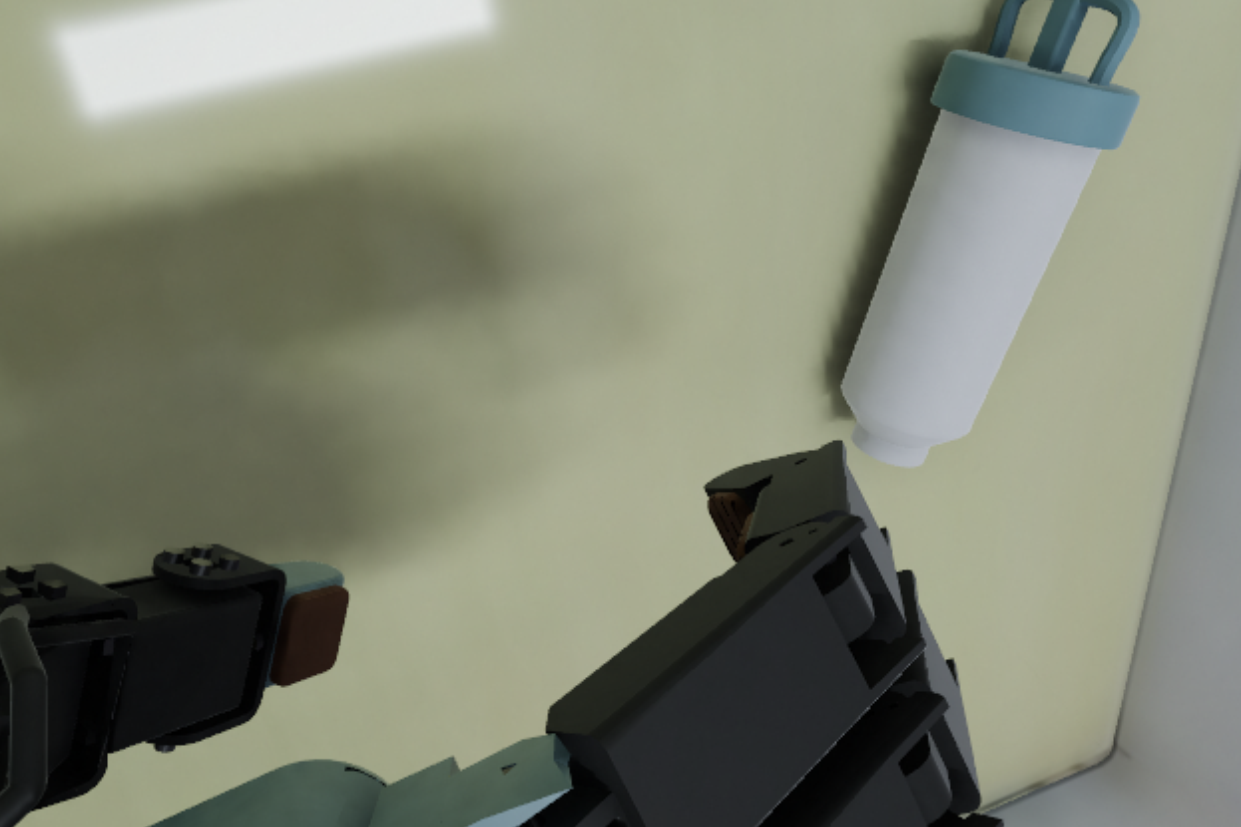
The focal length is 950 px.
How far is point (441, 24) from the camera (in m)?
0.250
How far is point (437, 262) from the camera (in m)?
0.279
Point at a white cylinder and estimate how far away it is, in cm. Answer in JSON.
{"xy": [927, 363], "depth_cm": 30.3}
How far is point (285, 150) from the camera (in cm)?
25.2
